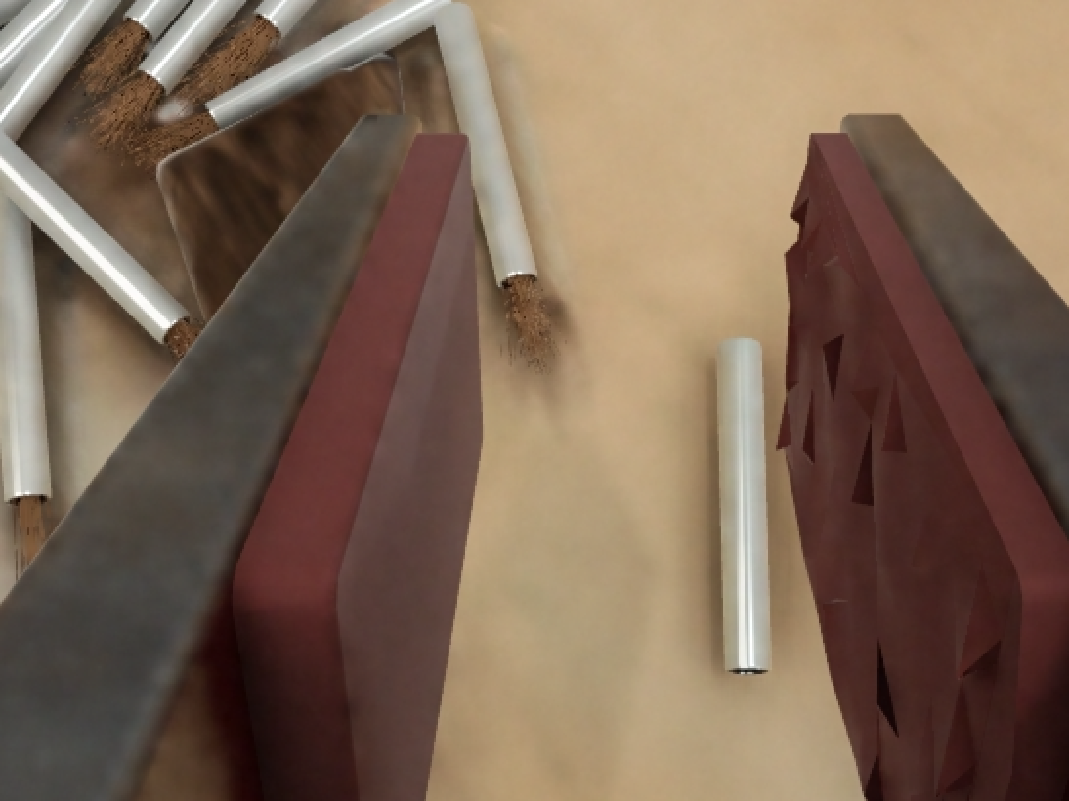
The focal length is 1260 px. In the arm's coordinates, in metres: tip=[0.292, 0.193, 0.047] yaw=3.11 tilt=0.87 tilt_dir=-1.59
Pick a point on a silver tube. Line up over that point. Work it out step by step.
Silver tube: at (751, 489)
Where the gripper would land: (619, 485)
Error right in the picture ≈ 0.012 m
Error up in the picture ≈ -0.002 m
Picture right, in the arm's axes = (cos(yaw), sin(yaw)) = (cos(3.11), sin(3.11)) = (-1.000, 0.032)
Picture up, in the arm's axes = (-sin(yaw), cos(yaw)) = (-0.032, -1.000)
Move = error right × picture right + error up × picture up = 0.012 × (-1.000, 0.032) + (-0.002) × (-0.032, -1.000) = (-0.012, 0.002) m
Target = tip + move = (0.292, 0.193) + (-0.012, 0.002) = (0.280, 0.195) m
Distance to move = √((-0.012)² + 0.002²) = 0.012 m
Already lined up (within 0.02 m)? 0.012 < 0.02, so yes
